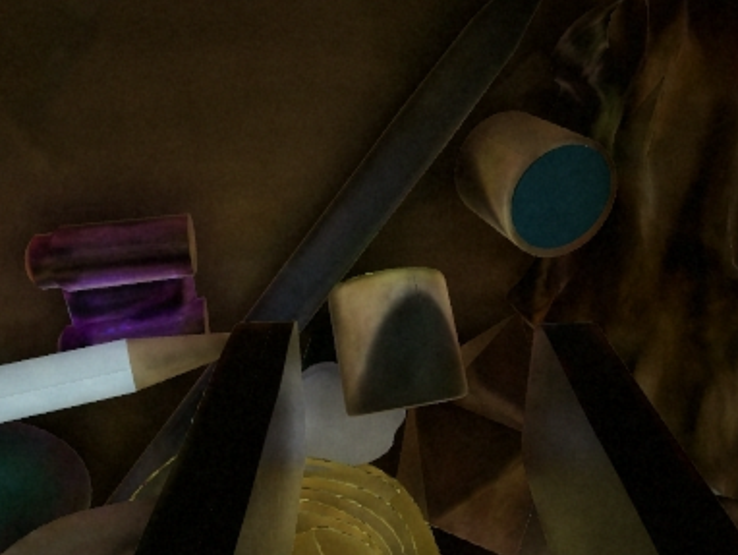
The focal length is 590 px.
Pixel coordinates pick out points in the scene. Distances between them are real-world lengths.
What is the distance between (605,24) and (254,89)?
0.174ft

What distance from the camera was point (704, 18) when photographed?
0.214ft

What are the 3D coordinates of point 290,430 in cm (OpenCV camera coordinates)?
(-0.8, 1.6, 6.3)

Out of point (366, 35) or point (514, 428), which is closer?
point (366, 35)

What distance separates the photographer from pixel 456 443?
0.359 feet

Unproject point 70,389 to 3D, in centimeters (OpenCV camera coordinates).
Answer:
(-3.8, 1.4, 7.7)

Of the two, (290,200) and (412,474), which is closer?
(290,200)

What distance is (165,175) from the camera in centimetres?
8.5

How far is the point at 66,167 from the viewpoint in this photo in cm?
8.0

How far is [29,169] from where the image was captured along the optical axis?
0.079 meters

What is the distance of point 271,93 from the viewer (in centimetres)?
8.4

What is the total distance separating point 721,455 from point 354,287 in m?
0.052

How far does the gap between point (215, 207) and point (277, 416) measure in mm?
43

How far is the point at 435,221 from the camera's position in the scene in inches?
4.01

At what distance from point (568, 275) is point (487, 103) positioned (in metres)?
0.032

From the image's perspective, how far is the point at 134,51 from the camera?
76 millimetres

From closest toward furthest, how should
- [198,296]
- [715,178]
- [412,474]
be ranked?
[715,178], [198,296], [412,474]
